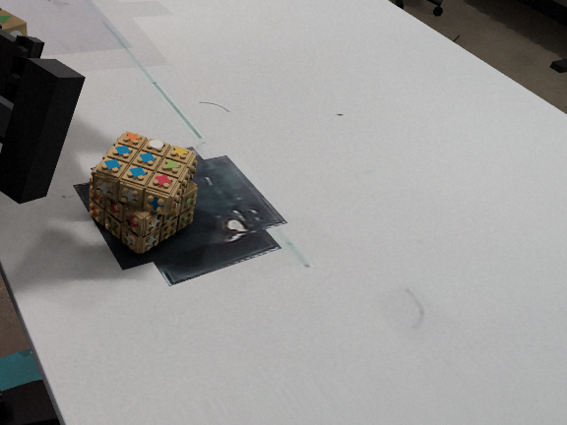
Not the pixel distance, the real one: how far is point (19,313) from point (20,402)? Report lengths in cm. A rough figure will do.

75 centimetres

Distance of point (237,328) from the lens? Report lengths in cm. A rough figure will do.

40 centimetres

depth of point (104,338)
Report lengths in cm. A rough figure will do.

36 centimetres

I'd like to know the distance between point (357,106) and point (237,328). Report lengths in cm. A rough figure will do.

38 centimetres

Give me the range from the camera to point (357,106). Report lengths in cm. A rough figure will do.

69 centimetres

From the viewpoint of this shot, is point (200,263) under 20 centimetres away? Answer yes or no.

no

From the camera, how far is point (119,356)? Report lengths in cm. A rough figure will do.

36 centimetres

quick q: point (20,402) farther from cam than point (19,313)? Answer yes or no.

yes

